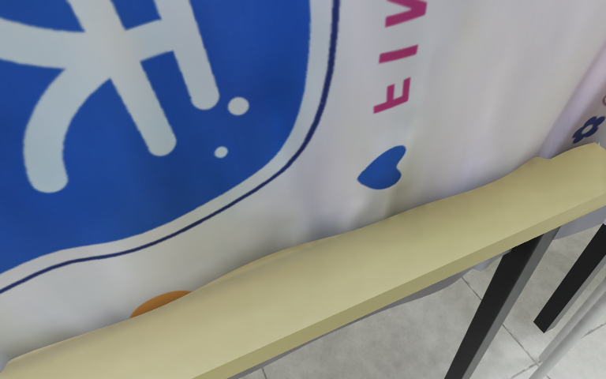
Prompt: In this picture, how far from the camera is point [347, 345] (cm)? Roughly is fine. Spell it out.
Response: One hundred five centimetres

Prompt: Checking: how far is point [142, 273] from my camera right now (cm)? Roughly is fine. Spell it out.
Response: Thirty centimetres

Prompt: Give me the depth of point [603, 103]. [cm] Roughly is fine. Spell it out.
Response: Thirty-eight centimetres

